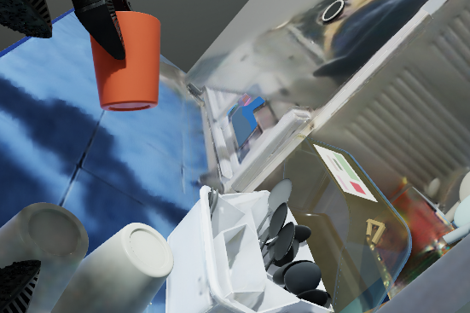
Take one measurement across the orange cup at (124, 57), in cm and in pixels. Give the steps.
Physical span ≈ 10.0 cm
Edge pixels: (124, 11), (124, 111)
Apparent span = 111 − 11 = 100 px
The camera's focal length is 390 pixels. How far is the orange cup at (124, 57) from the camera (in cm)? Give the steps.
Distance = focal length × physical span ÷ apparent span = 390 × 10.0 ÷ 100 = 39.0 cm
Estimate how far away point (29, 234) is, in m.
0.25
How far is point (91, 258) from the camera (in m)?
0.31
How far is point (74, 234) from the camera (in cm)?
27.2
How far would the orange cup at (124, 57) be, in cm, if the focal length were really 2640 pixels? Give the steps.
Distance = focal length × physical span ÷ apparent span = 2640 × 10.0 ÷ 100 = 264.0 cm
